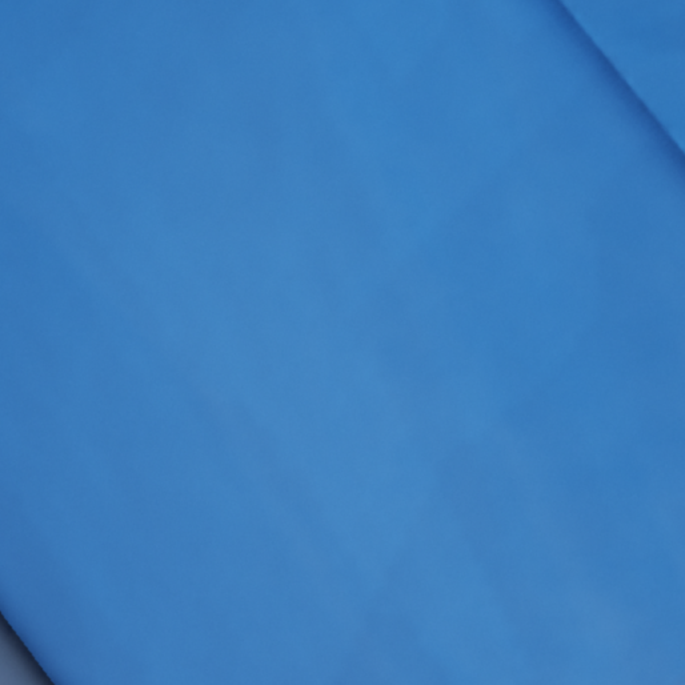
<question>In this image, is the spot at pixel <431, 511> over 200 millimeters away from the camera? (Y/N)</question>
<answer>Y</answer>
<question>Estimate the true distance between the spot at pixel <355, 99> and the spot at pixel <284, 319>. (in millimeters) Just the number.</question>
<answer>24</answer>
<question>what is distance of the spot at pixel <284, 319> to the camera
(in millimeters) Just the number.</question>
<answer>363</answer>
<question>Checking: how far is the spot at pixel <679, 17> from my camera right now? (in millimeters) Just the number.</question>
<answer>319</answer>
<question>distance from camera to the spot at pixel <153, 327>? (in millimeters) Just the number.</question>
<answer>374</answer>
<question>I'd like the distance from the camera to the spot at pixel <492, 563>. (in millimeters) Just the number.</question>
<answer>355</answer>
